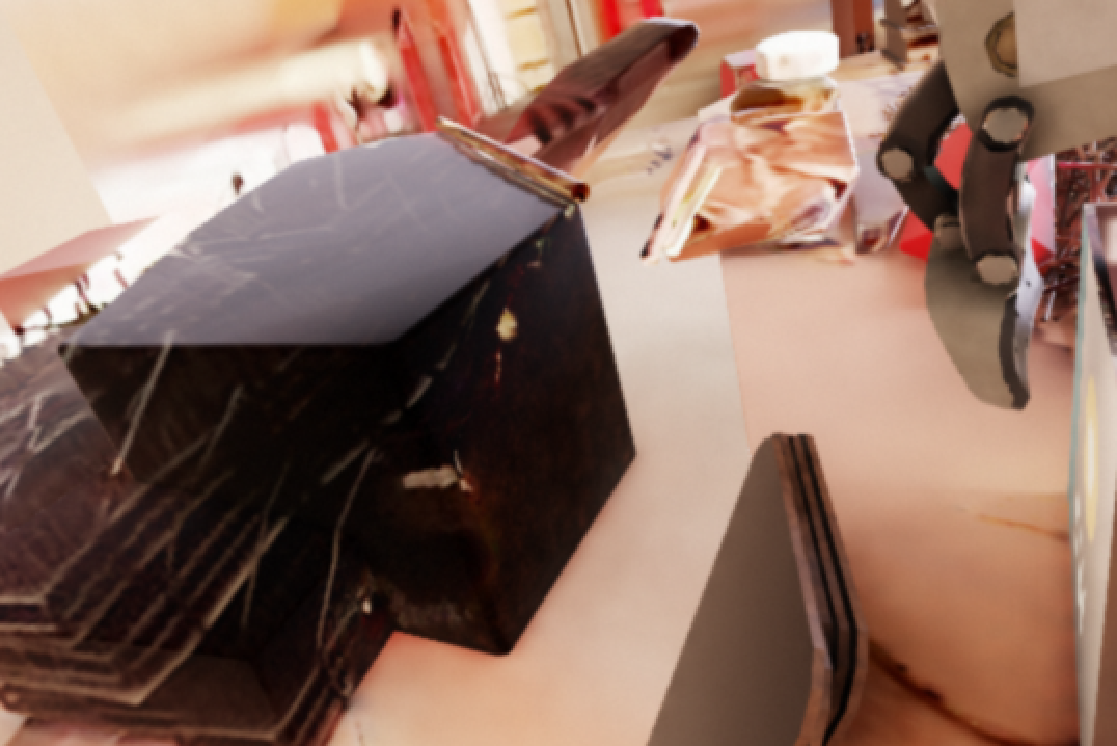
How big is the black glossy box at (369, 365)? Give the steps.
Real size ≈ 94.5 cm
Opposite edges: (133, 737), (498, 164)
Apparent size = √((498 - 133)² + (737 - 164)²) = 679 px
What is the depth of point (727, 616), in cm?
23.9
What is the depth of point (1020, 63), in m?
0.148
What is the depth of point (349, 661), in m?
0.896
